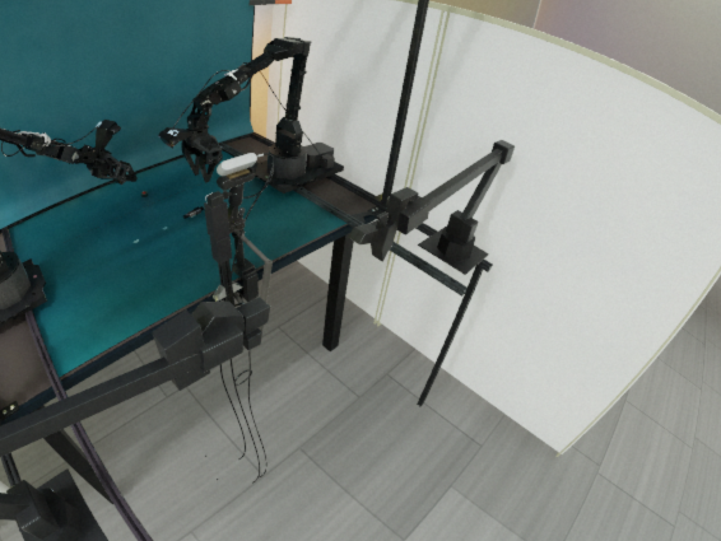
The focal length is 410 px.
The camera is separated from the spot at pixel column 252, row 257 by 40.4 in.
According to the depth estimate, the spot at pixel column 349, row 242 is 54.7 in from the camera.
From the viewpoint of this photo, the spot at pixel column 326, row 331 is 66.2 in away.
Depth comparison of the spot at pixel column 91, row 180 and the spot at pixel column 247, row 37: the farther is the spot at pixel column 247, row 37.
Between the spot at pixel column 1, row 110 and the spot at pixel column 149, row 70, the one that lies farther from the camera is the spot at pixel column 149, row 70.
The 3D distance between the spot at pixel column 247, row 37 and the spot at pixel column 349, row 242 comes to 34.6 in.
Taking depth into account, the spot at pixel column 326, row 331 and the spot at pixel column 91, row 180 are 42.7 in apart.
